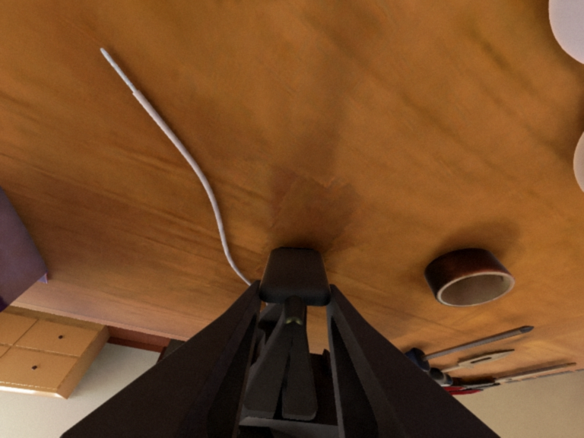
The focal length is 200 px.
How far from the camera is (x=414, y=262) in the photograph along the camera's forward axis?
0.455 feet

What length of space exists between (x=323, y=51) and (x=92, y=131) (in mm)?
106

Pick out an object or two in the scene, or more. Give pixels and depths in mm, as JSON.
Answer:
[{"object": "blue handled screwdriver", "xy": [414, 353], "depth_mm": 228}, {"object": "white wire", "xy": [167, 131], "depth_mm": 86}, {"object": "tape roll", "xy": [466, 265], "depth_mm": 119}]

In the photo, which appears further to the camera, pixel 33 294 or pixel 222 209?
pixel 33 294

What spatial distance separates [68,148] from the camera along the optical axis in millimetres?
97

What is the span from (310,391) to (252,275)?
0.081 m

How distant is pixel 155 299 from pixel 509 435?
2.726 feet

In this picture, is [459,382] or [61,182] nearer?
[61,182]

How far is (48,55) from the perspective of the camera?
2.91 inches

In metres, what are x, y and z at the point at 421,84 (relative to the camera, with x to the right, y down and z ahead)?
(0.048, -0.050, 0.074)

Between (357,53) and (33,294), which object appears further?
(33,294)

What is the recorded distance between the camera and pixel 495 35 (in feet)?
0.211

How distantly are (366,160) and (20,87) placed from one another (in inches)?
5.83

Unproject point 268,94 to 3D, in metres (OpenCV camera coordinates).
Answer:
(-0.009, -0.049, 0.078)

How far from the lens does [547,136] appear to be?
0.083 meters

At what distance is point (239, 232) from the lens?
12.8 cm

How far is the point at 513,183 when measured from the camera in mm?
97

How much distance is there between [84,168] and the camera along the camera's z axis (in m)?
0.104
